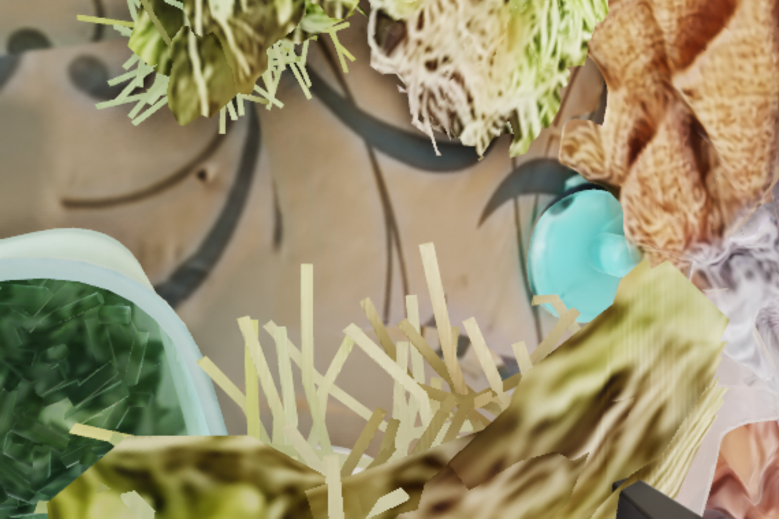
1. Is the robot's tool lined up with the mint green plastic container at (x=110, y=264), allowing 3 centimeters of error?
No.
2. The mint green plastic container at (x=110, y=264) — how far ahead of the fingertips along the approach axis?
5 centimeters.
